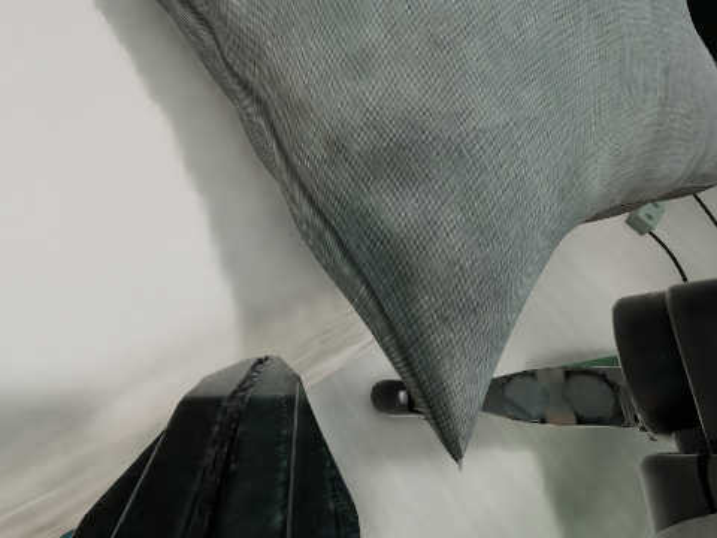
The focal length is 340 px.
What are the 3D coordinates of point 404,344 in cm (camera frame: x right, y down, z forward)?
(0.9, 1.6, 7.3)

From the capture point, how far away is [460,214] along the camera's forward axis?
67mm

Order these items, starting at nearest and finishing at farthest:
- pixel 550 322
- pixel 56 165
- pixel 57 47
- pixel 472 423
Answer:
pixel 472 423 < pixel 56 165 < pixel 57 47 < pixel 550 322

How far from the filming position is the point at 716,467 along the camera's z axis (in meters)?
0.145

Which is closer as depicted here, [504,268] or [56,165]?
[504,268]

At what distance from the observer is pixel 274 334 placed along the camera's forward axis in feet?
0.561

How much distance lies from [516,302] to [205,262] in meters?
0.136

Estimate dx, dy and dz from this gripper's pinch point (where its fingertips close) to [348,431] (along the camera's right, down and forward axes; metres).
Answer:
(0.001, 0.246, 0.486)

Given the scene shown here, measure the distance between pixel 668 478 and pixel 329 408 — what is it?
1.554 ft

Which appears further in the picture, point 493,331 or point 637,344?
point 637,344

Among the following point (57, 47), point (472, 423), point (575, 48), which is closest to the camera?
point (472, 423)

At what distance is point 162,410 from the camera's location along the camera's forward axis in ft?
0.500

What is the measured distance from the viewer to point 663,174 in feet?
0.542

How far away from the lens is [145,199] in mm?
155

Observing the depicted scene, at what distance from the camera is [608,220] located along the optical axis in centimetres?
108.2

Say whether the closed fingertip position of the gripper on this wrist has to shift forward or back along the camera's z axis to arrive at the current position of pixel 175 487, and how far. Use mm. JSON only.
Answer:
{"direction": "back", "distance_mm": 45}

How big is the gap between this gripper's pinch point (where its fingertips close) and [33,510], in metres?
0.168

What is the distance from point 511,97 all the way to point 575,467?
802mm

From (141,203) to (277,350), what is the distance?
105 mm

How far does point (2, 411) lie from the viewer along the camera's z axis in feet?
0.350

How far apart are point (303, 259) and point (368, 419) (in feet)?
1.591

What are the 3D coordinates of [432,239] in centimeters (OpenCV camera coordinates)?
(1.3, -0.6, 6.8)

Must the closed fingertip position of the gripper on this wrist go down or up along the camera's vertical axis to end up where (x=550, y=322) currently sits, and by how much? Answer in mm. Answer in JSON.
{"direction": "down", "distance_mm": 96}

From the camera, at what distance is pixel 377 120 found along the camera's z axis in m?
0.074

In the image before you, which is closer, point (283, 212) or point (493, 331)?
point (493, 331)

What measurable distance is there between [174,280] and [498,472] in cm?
66.8

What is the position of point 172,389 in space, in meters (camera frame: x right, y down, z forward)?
(-0.086, 0.055, 0.144)
